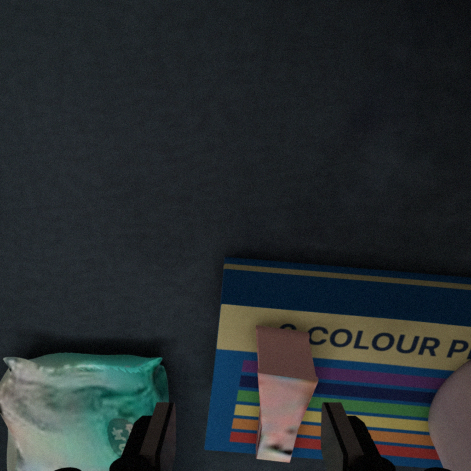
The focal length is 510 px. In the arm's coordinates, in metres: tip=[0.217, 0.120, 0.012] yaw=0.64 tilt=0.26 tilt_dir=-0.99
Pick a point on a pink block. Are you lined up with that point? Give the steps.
Pink block: pixel (292, 381)
Where the gripper would land: (247, 336)
Gap right in the image ≈ 0.020 m
Gap up in the image ≈ 0.001 m
Image right, in the arm's axes = (cos(yaw), sin(yaw)) = (cos(0.64), sin(0.64)) = (0.802, 0.597)
Image up, in the arm's axes = (-sin(yaw), cos(yaw)) = (-0.597, 0.802)
Move = gap right × image right + gap up × image up = 0.020 × (0.802, 0.597) + 0.001 × (-0.597, 0.802) = (0.015, 0.013) m
New position = tip + move = (0.217, 0.120) + (0.015, 0.013) = (0.232, 0.133) m
Distance to move = √(0.015² + 0.013²) = 0.01985 m
Lined up (within 0.02 m)? 0.01985 < 0.02, so yes
